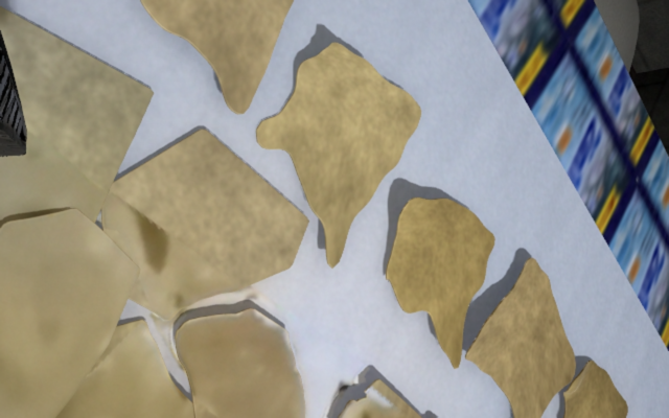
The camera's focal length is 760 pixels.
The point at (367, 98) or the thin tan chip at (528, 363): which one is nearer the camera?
The point at (367, 98).
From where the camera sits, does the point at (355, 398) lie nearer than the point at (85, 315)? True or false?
False.
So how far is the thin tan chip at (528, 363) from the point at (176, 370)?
23.7 cm.
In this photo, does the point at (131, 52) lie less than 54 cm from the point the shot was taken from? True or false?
True.
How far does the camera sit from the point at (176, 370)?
31.0 cm.
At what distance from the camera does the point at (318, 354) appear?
35.9 cm.
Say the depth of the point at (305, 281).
35.6 cm.
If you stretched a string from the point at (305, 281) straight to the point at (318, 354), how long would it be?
3.5 cm.
